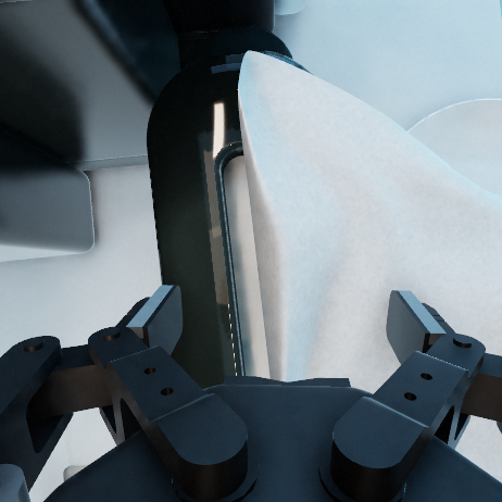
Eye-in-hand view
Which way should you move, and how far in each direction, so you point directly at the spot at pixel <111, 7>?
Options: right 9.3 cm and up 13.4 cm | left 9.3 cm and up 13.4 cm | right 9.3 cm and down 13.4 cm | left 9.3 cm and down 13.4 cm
left 9.3 cm and up 13.4 cm
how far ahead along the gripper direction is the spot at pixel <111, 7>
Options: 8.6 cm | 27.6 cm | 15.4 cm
8.6 cm
